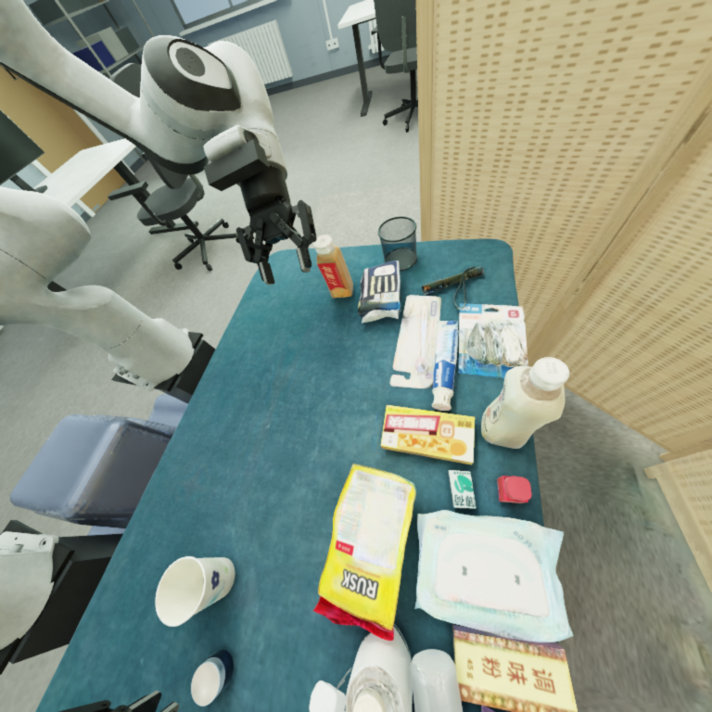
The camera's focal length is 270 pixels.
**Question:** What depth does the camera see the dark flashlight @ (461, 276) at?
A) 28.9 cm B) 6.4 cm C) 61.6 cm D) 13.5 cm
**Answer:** C)

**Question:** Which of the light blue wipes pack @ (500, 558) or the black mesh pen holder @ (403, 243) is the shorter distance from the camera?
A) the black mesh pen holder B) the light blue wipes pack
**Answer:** B)

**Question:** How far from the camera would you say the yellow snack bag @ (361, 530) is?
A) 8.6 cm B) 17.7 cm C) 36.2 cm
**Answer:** C)

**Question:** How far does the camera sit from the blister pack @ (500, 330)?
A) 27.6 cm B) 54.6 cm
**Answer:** B)

